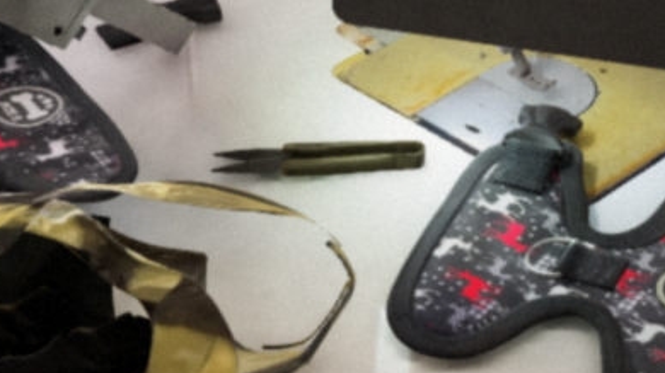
How far off is the thread snips located at x=384, y=150 from whoever took this picture?
Answer:
Somewhere near 96.3 centimetres.
How far does the camera sit from the spot at x=372, y=138?
Answer:
Around 98.1 centimetres.
Does the spot at x=213, y=329 lie beyond 100 centimetres of the camera? (yes/no)
Answer:
no
Depth reading at the spot at x=481, y=152?
Answer:
Estimated at 95.4 centimetres.
What's the depth of the spot at x=473, y=125 in this frame?
Answer:
That's 98.7 centimetres.
Determine whether the spot at x=38, y=220 or the spot at x=152, y=86 is closer to the camera.
Answer:
The spot at x=38, y=220 is closest.
I'd like the distance from the camera to the spot at x=12, y=336.
Answer:
Somewhere near 79.8 centimetres.
